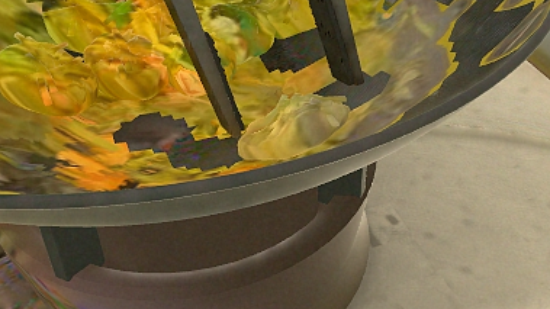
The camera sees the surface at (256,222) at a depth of 41 cm.
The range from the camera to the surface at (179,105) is 38 cm.
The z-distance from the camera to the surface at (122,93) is 38 cm.
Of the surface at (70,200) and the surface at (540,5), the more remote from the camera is the surface at (540,5).
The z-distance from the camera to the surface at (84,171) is 31 cm.
